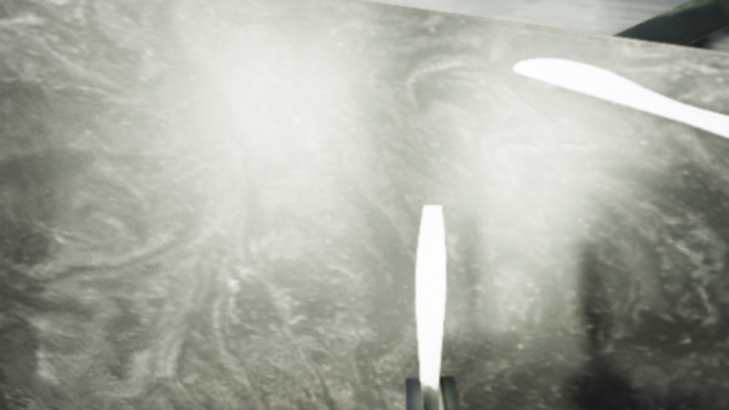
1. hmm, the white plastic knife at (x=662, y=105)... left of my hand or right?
right
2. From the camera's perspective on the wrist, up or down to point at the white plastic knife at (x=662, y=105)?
up
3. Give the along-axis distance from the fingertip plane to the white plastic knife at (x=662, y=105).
approximately 7.0 cm
